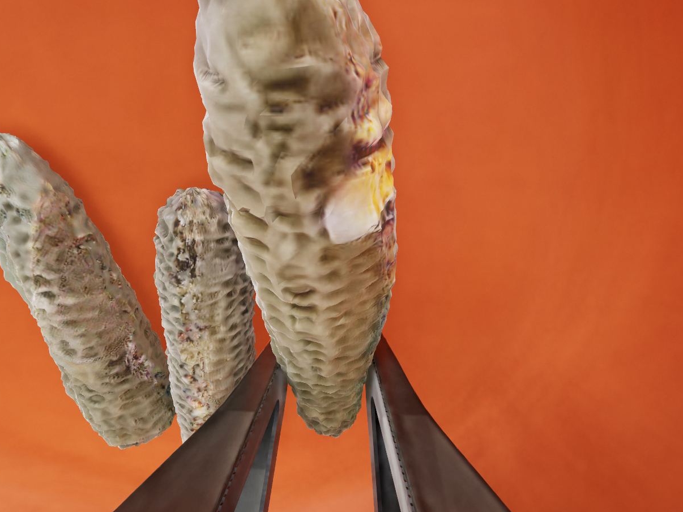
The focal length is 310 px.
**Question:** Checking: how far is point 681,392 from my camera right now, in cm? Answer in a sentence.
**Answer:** Seen from the camera, point 681,392 lies at a depth of 8.3 cm.

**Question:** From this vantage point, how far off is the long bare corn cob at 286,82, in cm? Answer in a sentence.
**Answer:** Measured from the camera, the long bare corn cob at 286,82 is 3.4 cm away.

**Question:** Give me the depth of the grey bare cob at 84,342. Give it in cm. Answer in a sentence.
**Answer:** From the lens, the grey bare cob at 84,342 is about 9.0 cm away.

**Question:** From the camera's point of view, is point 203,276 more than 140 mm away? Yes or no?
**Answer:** No

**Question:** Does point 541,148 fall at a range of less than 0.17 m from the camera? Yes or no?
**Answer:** Yes

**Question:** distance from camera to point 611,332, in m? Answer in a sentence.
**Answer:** The distance between the lens and point 611,332 is 0.098 m.

